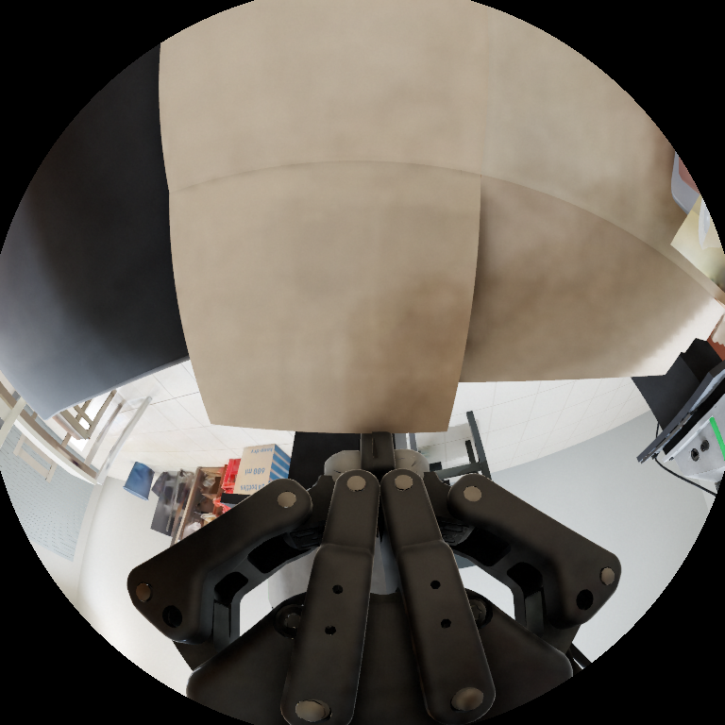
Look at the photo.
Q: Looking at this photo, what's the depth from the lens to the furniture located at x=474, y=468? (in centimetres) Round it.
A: About 125 centimetres.
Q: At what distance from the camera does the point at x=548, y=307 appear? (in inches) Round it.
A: About 3 inches.
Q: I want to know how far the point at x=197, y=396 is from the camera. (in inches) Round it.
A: About 55 inches.
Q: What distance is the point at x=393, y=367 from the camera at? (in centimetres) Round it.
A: About 7 centimetres.
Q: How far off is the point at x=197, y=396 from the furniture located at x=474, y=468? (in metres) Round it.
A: About 1.69 metres.
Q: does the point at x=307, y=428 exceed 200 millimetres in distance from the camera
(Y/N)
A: N.
